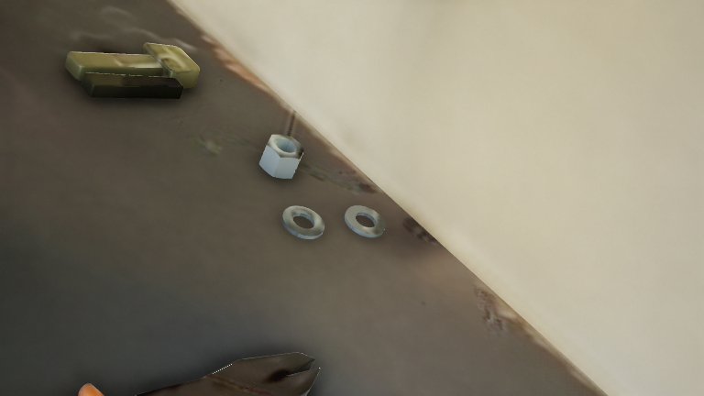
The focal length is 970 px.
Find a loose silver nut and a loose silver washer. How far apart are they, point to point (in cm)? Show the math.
Loose silver nut: at (286, 161), depth ~ 51.7 cm
Loose silver washer: at (378, 220), depth ~ 52.5 cm
Difference across the image ~ 5.8 cm
Depth difference = 52.5 - 51.7 = 0.8 cm
Straight-line distance = sqrt(difference across the image**2 + depth difference**2) = sqrt(5.8**2 + 0.8**2) = 5.9 cm
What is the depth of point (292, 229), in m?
0.49
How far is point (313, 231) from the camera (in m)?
0.50
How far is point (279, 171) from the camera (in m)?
0.52
